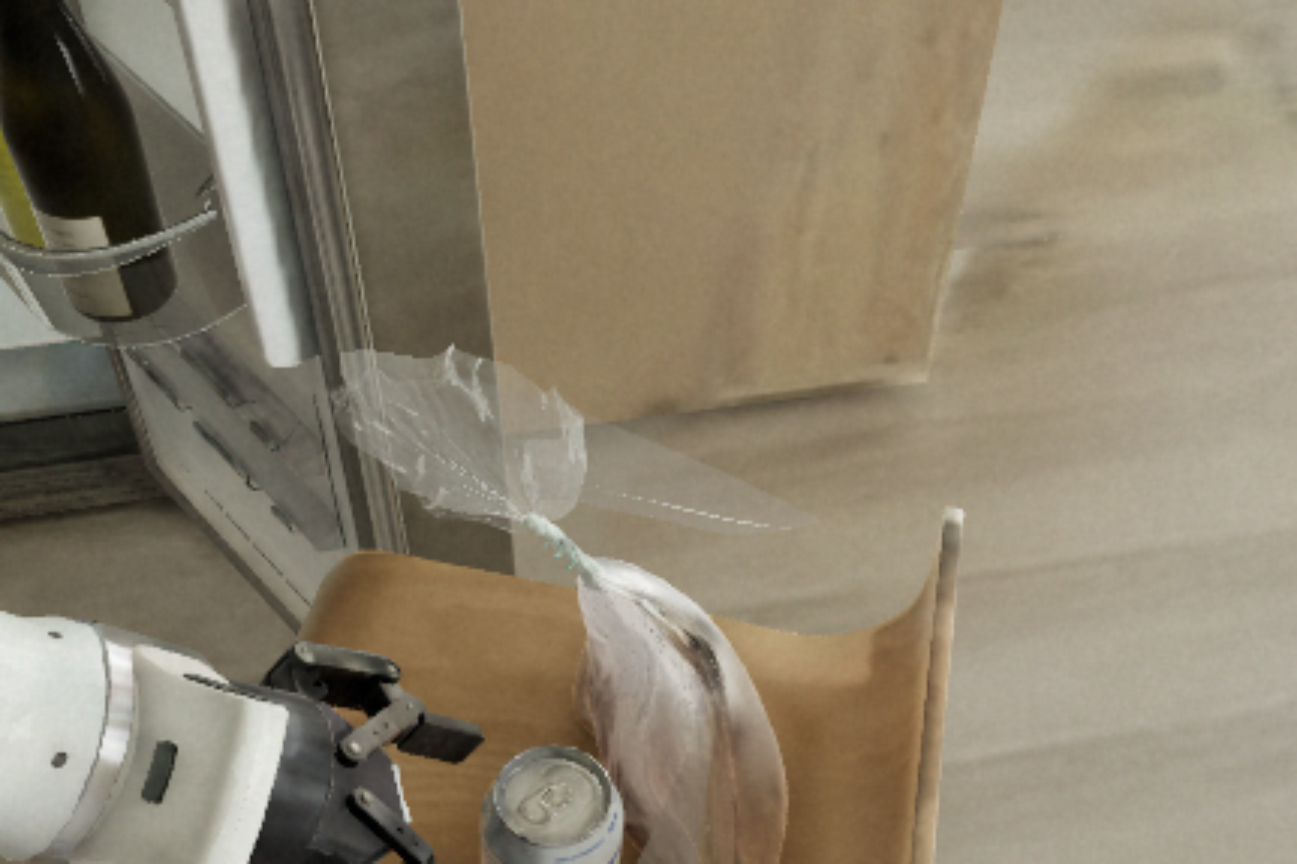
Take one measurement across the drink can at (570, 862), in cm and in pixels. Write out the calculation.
Actual size ~ 6.3 cm
Edge pixels: (482, 862), (619, 862)
Apparent size = 619 - 482 = 137 px
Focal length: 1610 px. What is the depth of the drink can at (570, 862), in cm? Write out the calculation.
Distance from the camera = focal length * actual size / apparent size = 1610 * 6.3 / 137 = 74.0 cm
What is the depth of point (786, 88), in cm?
156.8
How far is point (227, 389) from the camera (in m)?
1.201
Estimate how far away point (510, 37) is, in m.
1.460
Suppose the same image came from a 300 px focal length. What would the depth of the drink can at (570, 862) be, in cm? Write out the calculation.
Distance from the camera = focal length * actual size / apparent size = 300 * 6.3 / 137 = 13.8 cm
